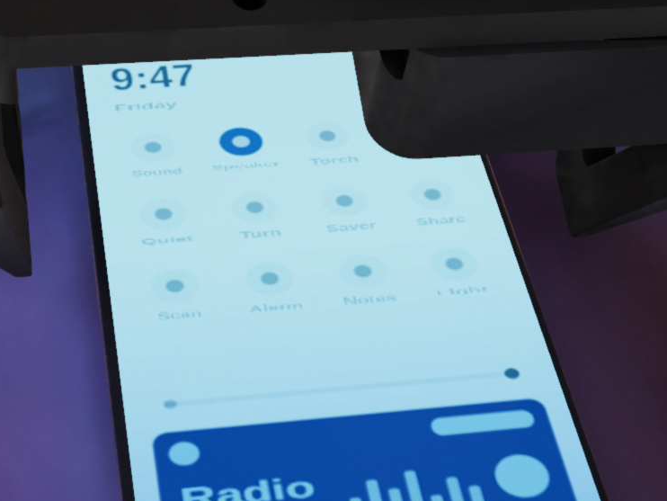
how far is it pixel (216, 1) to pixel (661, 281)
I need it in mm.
About 149 millimetres.
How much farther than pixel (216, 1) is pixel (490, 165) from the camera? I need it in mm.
About 128 millimetres.
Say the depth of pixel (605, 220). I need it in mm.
About 286 millimetres.
